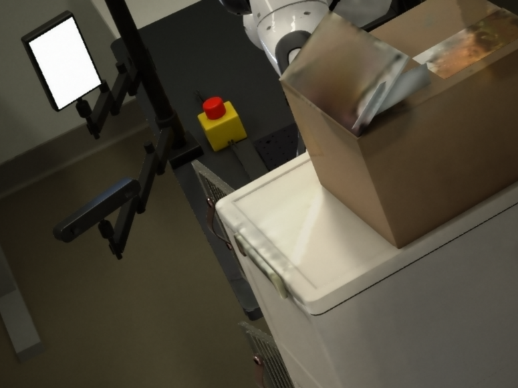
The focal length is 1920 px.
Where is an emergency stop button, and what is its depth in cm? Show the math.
Pixel: (229, 126)
Endpoints: (209, 99), (229, 141)
Span in the image = √((229 − 209)² + (141 − 99)²) = 47 px
Real span ≈ 9.0 cm
Depth = focal length × real span ÷ span in the image = 1920 × 9.0 ÷ 47 = 367.7 cm
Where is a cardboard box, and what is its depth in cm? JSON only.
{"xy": [413, 147], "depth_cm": 216.4}
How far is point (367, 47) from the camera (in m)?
2.19
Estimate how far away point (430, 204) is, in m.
2.20
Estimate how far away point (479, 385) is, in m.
2.33
